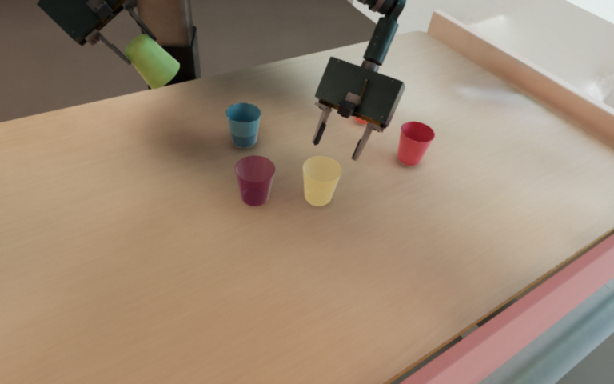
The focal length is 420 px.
Between the green cup at 152,72 and pixel 297,160, the one more in the foreground is the green cup at 152,72.
Between the yellow cup at 325,170 and pixel 237,306, the one more in the foreground is pixel 237,306.
Between the pink cup at 410,150 and the purple cup at 258,190, the one more in the foreground is the purple cup.
Between pixel 473,243 and the blue cup at 247,113, the one more in the foreground is pixel 473,243.
